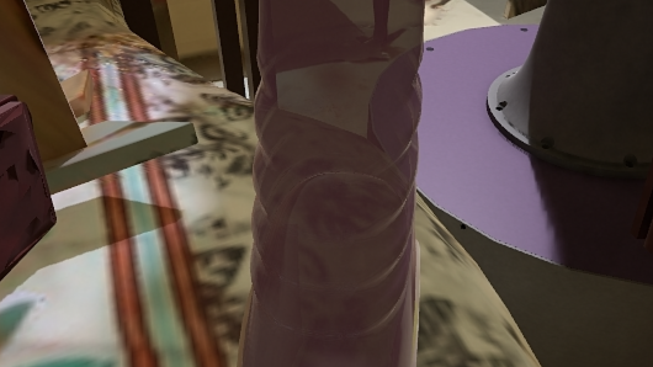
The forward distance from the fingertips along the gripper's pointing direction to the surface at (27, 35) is 17.1 cm.
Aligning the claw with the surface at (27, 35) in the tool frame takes 14.6 cm to the left and 1.2 cm down.
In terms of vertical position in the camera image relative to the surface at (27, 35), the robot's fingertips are further down.
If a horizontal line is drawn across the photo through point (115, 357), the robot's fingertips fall above it.
